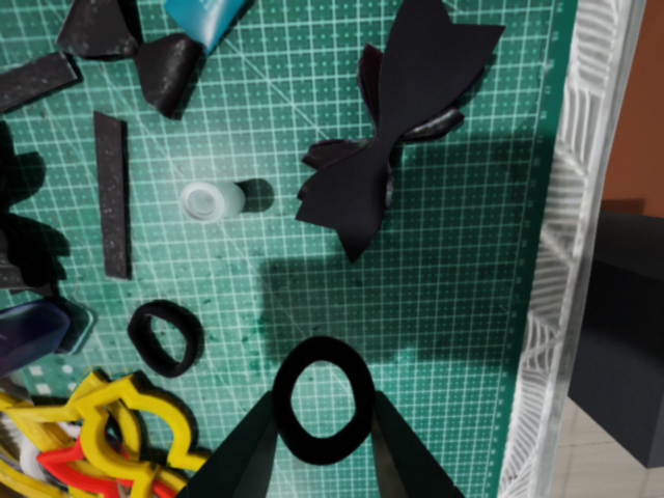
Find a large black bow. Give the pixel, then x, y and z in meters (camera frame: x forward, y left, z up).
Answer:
[433,43], at (0.092, -0.036, 0.073)

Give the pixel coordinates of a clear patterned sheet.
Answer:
(558, 281)

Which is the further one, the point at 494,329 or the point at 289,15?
the point at 494,329

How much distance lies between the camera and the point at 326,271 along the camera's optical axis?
139 millimetres

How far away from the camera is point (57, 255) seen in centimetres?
13.6

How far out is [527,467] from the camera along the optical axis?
7.10 inches

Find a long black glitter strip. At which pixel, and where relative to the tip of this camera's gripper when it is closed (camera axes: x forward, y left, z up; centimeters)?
(113, 163), offset (3.2, 9.8, 9.2)

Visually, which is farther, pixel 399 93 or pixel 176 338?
pixel 176 338

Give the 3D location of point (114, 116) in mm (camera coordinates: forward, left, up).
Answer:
(119, 99, 60)

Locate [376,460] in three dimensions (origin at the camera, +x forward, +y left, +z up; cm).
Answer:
(7.5, -1.3, -6.1)

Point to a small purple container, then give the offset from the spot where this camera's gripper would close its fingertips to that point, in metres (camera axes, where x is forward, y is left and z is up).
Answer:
(21, 333), offset (0.032, 0.141, 0.013)

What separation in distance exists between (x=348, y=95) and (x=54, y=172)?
5.65 inches

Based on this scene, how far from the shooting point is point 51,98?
11.6 centimetres

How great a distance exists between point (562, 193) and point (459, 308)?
0.08 m

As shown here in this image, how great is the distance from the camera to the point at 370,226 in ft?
0.36

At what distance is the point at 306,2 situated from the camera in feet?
0.35

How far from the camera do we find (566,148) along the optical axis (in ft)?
0.41

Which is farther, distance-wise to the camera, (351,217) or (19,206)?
(19,206)

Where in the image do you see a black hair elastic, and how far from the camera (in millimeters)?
(311, 448), 87 millimeters

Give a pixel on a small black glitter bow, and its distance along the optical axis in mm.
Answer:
(92, 36), 104 mm

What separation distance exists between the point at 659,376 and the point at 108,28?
351 millimetres

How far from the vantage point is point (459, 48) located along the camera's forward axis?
0.302ft

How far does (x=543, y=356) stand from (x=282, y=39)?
0.22 metres
